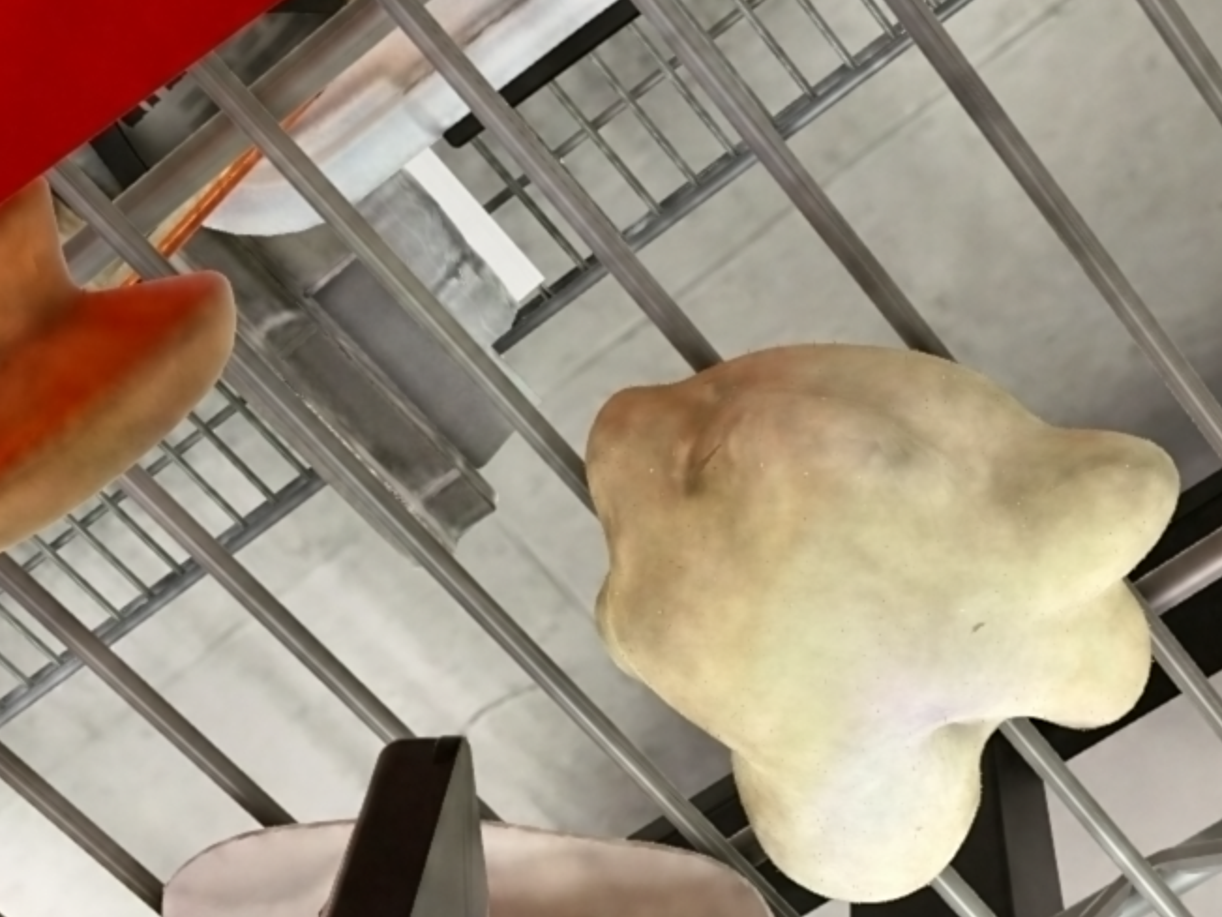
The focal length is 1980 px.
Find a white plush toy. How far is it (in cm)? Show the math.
Pixel: (928, 593)
Edges: (716, 365), (1020, 716)
Size in pixels = √((1020 − 716)² + (716 − 365)²) = 464 px
Physical size ≈ 4.7 cm
Distance = focal length × physical size ÷ size in pixels = 1980 × 4.7 ÷ 464 = 20.1 cm
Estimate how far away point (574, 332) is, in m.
0.991
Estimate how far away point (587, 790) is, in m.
1.120
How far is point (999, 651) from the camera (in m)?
0.197
